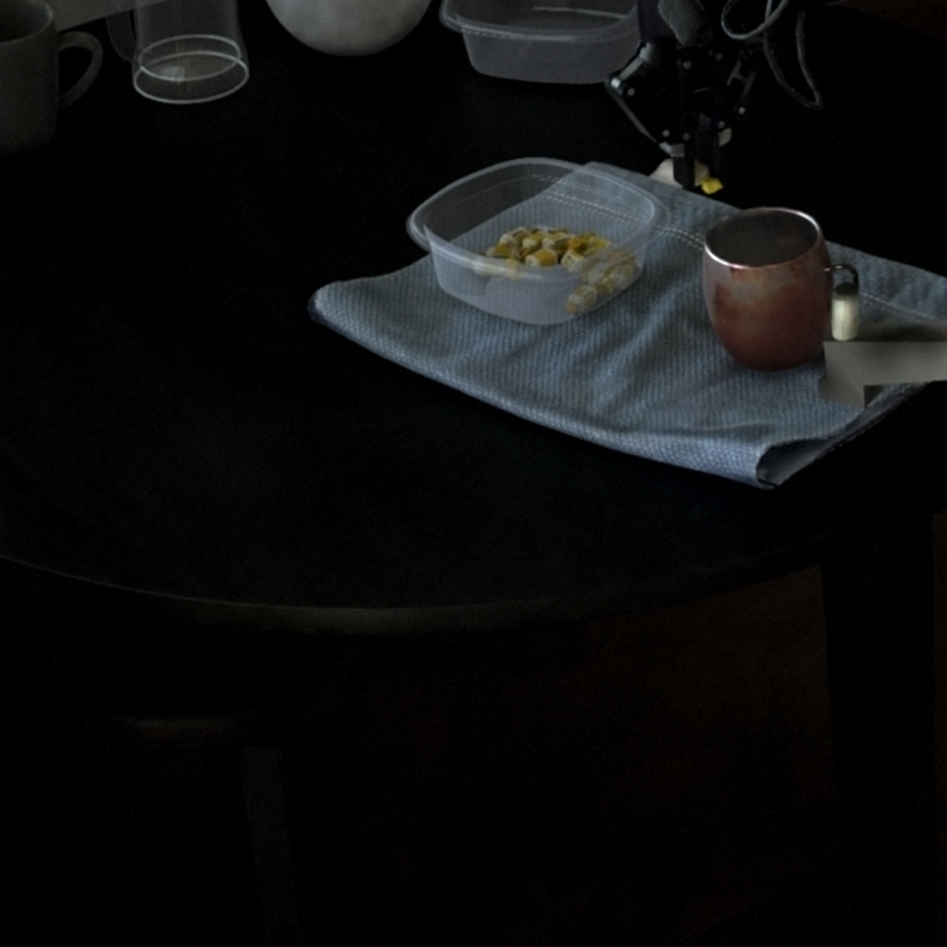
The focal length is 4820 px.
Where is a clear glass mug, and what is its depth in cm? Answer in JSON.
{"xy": [189, 19], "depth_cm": 392.1}
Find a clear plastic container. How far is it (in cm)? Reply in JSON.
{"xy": [463, 210], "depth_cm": 366.6}
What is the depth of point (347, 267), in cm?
369.6
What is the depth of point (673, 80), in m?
3.439
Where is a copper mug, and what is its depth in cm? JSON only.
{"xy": [768, 249], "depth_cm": 354.5}
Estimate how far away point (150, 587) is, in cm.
329.7
